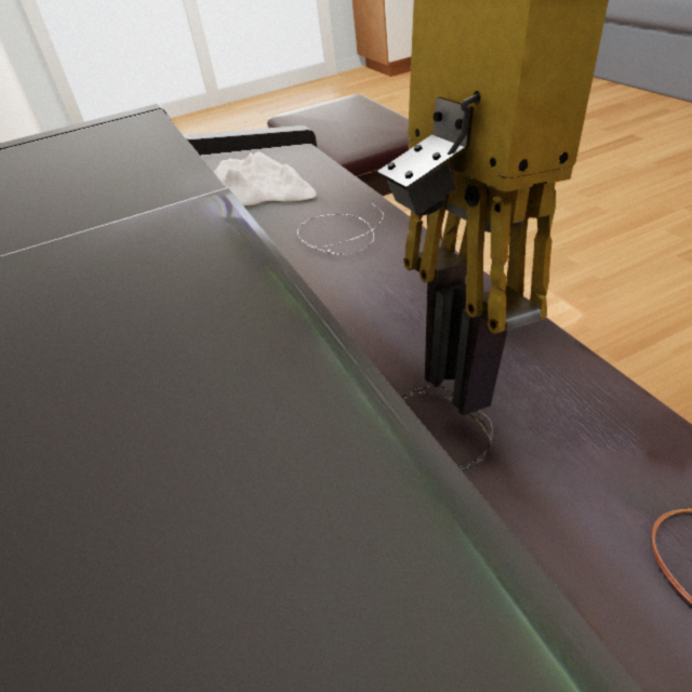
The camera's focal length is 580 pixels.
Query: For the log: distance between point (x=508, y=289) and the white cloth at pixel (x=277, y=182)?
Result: 44.6cm
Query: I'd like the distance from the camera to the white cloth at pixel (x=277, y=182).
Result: 69.1cm
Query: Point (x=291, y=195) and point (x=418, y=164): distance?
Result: 42.2cm
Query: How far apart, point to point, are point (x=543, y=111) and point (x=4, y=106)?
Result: 204.0cm
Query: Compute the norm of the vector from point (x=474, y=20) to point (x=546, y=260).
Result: 11.4cm
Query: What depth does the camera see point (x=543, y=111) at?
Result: 24.1cm
